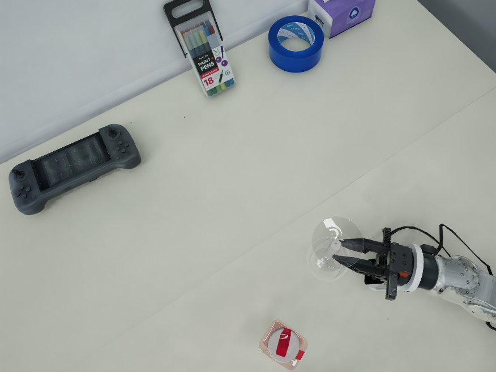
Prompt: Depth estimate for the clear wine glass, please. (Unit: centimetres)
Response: About 51.2 centimeters

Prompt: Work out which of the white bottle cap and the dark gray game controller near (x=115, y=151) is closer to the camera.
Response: The white bottle cap

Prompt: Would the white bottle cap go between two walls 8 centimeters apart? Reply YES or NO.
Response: YES

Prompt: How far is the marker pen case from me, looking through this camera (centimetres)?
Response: About 74.9 centimeters

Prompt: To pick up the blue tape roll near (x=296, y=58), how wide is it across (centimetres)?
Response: About 11.6 centimeters

